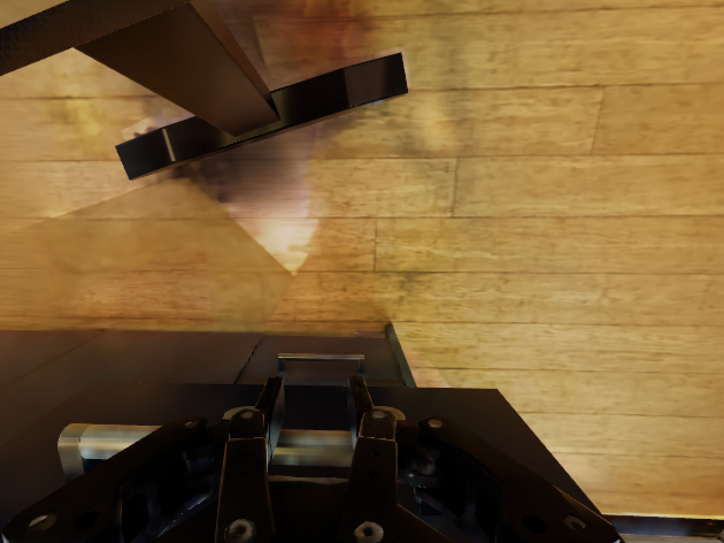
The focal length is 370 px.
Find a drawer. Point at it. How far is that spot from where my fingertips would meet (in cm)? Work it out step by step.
Where the fingertips would meet: pixel (314, 393), depth ≈ 17.6 cm
Drawer: pixel (305, 358), depth ≈ 72.9 cm
Ahead = object depth - fingertip depth = 72.9 - 17.6 = 55.3 cm
Right of the fingertips ≈ -2.8 cm
Down from the fingertips ≈ 2.9 cm
Distance = √(ahead² + right² + down²) = √(55.3² + (-2.8)² + 2.9²) = 55.4 cm
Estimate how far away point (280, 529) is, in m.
0.08
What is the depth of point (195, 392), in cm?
27.1
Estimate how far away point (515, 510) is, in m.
0.09
